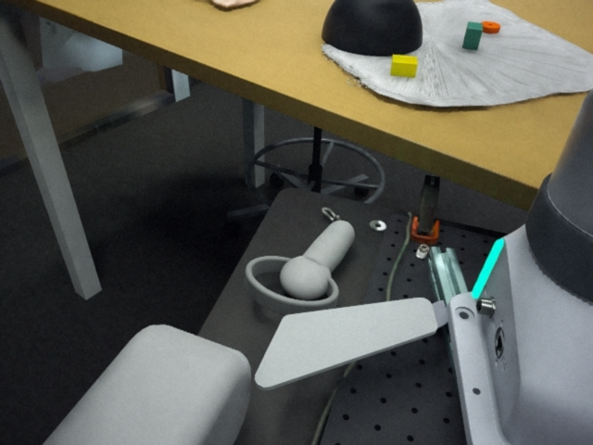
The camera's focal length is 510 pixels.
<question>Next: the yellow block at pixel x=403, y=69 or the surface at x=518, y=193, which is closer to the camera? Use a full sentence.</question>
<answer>Weighing the yellow block at pixel x=403, y=69 against the surface at x=518, y=193 for camera distance, the nearer is the surface at x=518, y=193.</answer>
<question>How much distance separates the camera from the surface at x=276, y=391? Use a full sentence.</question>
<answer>The estimated depth of the surface at x=276, y=391 from the camera is 1.4 feet.</answer>
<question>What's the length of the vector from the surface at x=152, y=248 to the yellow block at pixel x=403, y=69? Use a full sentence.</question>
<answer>A straight line from the surface at x=152, y=248 to the yellow block at pixel x=403, y=69 would be 4.6 feet long.</answer>
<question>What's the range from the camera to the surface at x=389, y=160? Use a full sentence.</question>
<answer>Seen from the camera, the surface at x=389, y=160 lies at a depth of 8.0 feet.</answer>
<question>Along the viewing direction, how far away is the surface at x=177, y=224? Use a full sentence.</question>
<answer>The range from the camera to the surface at x=177, y=224 is 6.6 feet.</answer>
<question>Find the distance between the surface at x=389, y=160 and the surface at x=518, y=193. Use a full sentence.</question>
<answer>The actual distance between the surface at x=389, y=160 and the surface at x=518, y=193 is close to 6.4 feet.</answer>
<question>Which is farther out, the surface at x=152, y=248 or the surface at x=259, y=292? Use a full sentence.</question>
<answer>Ranking the surface at x=152, y=248 and the surface at x=259, y=292 by depth, the farther comes out as the surface at x=152, y=248.</answer>
